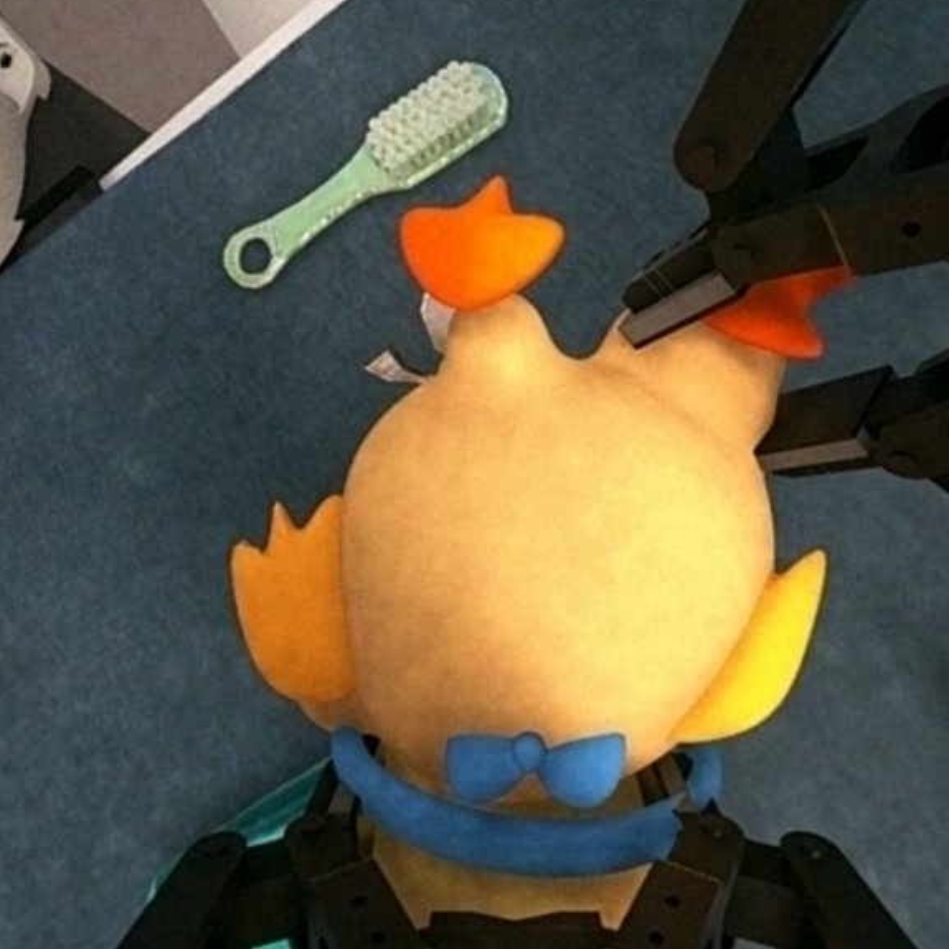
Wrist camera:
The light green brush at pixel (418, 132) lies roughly 26.3 cm from the fingertips.
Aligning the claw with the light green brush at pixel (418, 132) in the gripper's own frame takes 4.0 cm left and 22.0 cm up.
